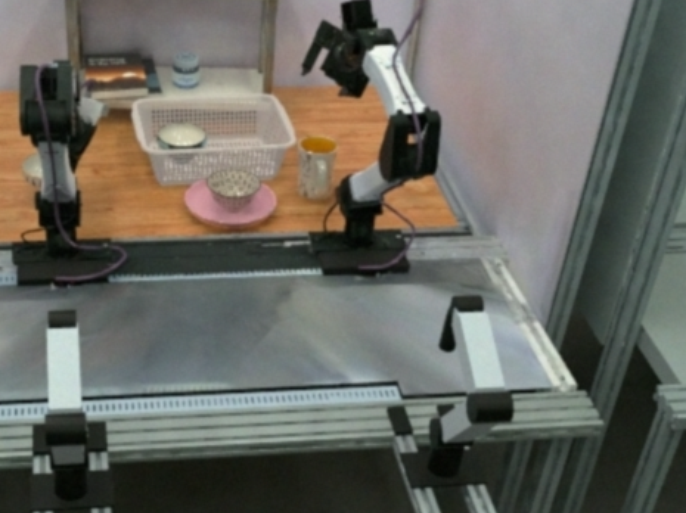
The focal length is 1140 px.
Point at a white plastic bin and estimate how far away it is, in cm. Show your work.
Location: (145, 121)
Opposite edges: (140, 142), (294, 134)
Span in the image = sqrt((294 - 140)^2 + (142 - 134)^2) = 154 px
True span: about 34.7 cm
Depth = focal length * true span / span in the image = 1140 * 34.7 / 154 = 256.9 cm
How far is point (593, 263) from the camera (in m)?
2.304
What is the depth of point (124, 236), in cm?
239.0
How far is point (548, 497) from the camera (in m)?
2.173
